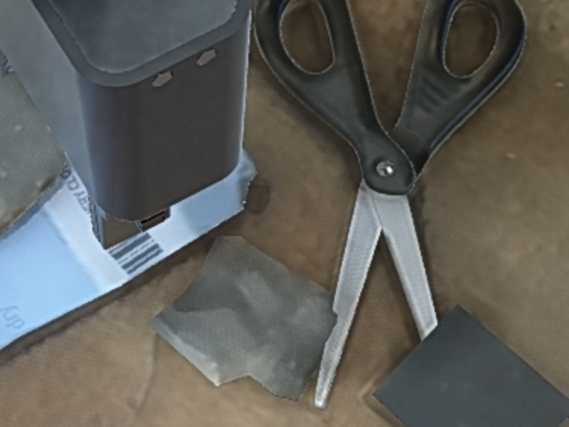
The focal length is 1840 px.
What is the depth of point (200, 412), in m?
0.608
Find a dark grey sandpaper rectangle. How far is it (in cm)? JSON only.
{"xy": [489, 411], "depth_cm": 59.8}
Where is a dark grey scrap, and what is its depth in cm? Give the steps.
Pixel: (235, 330)
Opposite edges: (188, 286), (319, 367)
Apparent size = sqrt((319 - 188)^2 + (367 - 286)^2) = 154 px
Physical size ≈ 5.2 cm
Distance from the camera = focal length * physical size / apparent size = 1840 * 5.2 / 154 = 62.1 cm
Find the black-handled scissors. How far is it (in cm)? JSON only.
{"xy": [335, 94], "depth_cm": 65.4}
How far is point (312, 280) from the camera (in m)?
0.629
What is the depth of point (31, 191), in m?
0.643
